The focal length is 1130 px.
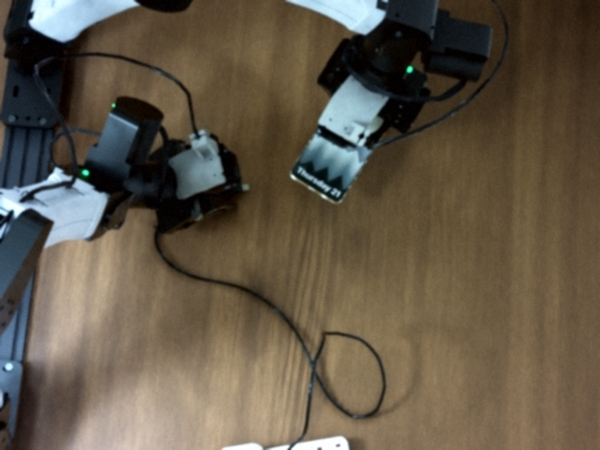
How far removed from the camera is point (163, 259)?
55.06 inches

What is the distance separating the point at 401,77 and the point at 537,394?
428 millimetres

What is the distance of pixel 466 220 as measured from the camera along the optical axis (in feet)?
4.724

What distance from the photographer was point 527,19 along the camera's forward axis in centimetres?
151.9

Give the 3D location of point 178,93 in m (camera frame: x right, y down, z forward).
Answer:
(-0.158, -0.171, 1.470)

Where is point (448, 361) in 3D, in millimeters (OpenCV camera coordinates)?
(183, 168, 1391)

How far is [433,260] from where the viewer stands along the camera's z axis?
1.424 m

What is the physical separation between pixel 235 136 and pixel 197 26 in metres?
0.161

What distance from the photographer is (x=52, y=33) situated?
4.263 feet

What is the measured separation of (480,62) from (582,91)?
0.329 metres

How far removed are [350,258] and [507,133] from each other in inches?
10.54

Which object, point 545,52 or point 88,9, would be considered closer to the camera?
point 88,9

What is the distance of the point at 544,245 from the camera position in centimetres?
143.5

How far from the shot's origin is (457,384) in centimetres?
138.3

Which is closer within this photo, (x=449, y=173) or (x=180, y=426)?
(x=180, y=426)

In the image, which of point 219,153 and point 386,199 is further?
point 386,199

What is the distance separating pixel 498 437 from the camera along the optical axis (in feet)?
4.490

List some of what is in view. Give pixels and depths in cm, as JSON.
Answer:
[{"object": "black charger cable", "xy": [324, 390], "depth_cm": 136.3}]
